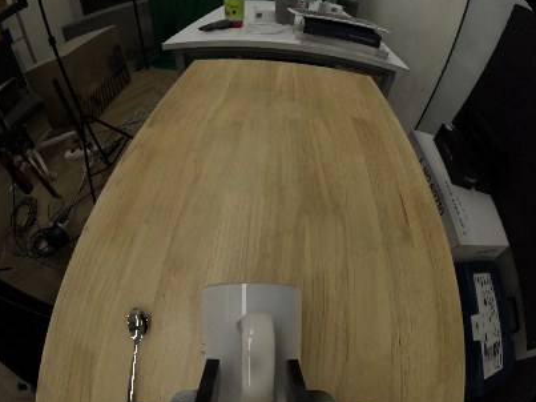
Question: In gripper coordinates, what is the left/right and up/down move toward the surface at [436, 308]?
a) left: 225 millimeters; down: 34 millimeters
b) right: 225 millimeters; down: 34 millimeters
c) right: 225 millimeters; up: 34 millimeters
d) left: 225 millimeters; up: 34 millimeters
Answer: b

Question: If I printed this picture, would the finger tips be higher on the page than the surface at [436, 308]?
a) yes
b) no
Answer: b

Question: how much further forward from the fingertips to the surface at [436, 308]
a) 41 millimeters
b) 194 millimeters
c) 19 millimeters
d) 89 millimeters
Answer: d

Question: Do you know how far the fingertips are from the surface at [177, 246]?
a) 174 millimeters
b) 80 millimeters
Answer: a

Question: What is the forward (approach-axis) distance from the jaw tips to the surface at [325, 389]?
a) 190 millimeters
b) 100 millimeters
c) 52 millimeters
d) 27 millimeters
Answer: c

